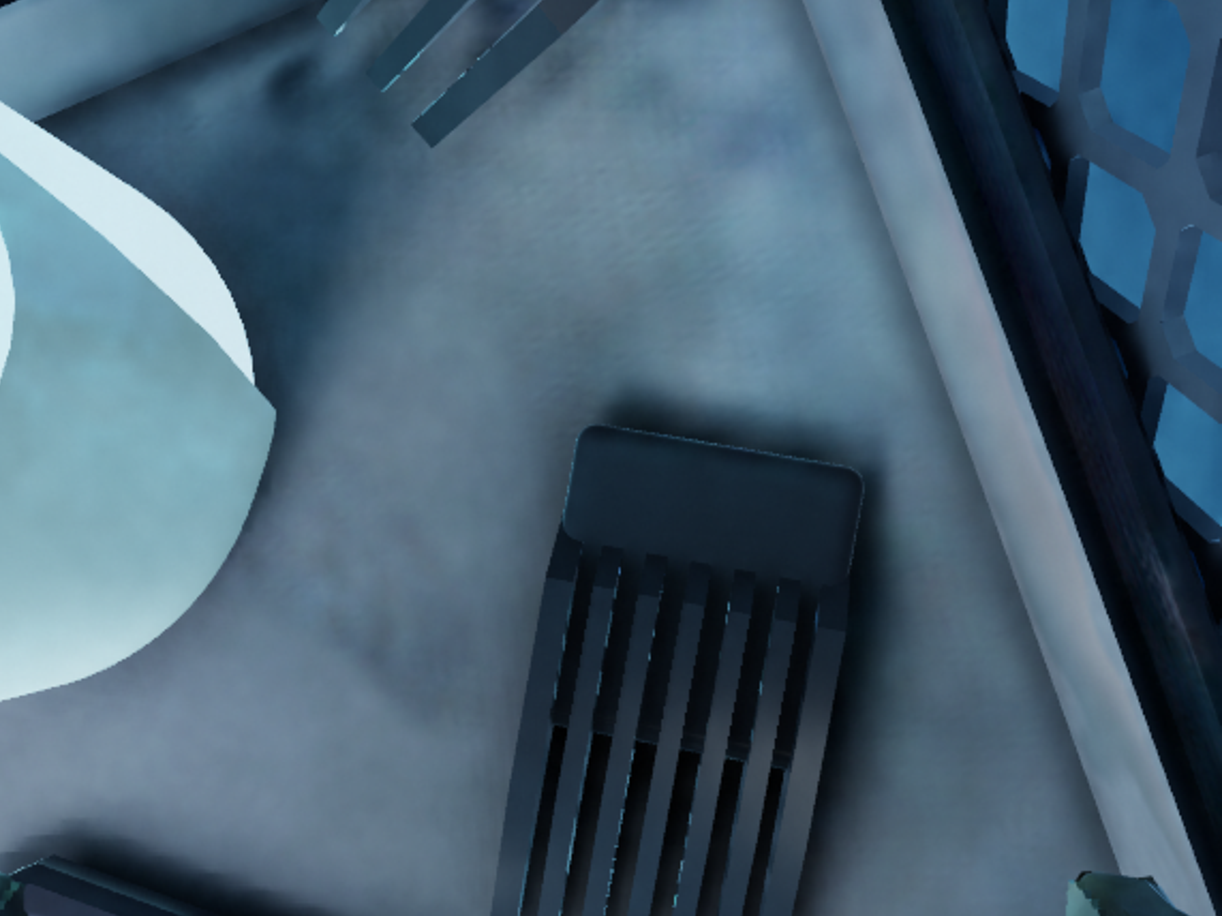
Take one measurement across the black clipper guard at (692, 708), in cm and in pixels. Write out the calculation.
Real size: about 3.4 cm
Edges: (528, 679), (827, 733)
Size in the image = sqrt((827 - 528)^2 + (733 - 679)^2) = 304 px
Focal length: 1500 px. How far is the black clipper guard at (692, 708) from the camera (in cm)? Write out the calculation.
Depth = focal length * real size / size in the image = 1500 * 3.4 / 304 = 16.8 cm
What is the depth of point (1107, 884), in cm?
9.5
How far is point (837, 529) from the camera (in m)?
0.172
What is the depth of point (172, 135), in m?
0.189
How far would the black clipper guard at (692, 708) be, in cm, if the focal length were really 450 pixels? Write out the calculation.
Depth = focal length * real size / size in the image = 450 * 3.4 / 304 = 5.0 cm
